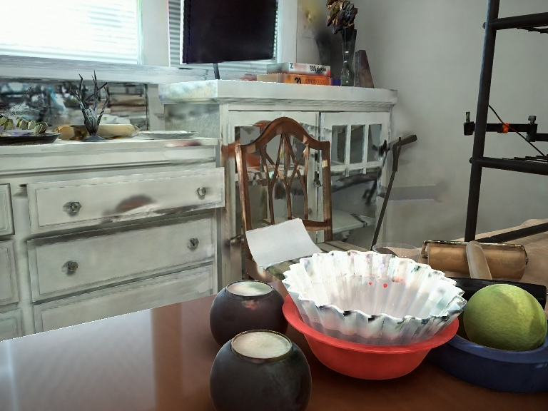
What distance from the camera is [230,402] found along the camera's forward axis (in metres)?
0.301

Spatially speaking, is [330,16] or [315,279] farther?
[330,16]

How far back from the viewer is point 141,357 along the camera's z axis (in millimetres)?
412

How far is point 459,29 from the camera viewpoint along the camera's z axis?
6.967ft

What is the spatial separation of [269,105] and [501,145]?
1.010m

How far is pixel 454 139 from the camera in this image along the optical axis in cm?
220.1

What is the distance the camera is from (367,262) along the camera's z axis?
1.574ft

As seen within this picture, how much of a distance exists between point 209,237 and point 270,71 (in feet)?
2.783

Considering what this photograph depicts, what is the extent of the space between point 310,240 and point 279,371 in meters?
1.457

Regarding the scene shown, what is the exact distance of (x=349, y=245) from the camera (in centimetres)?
182.6

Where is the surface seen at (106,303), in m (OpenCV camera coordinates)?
(-0.570, 0.334, 1.620)

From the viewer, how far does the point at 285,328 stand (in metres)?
0.413

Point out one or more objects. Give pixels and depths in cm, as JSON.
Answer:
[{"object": "candle holder", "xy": [276, 343], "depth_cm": 32.8}, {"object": "red round container", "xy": [364, 367], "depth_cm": 36.6}, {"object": "drawer", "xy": [148, 197], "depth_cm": 155.9}, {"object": "black metal shoe rack", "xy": [486, 161], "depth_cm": 62.4}, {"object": "paper coffee filter", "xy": [334, 280], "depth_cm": 46.6}, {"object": "wooden chair", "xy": [284, 124], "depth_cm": 179.2}]

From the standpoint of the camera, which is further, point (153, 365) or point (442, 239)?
point (442, 239)

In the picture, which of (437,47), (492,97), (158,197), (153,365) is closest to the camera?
(153,365)

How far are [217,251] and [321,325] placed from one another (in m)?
1.556

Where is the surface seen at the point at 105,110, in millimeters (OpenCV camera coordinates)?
(-693, -393, 1962)

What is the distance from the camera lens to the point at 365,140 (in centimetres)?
234.0
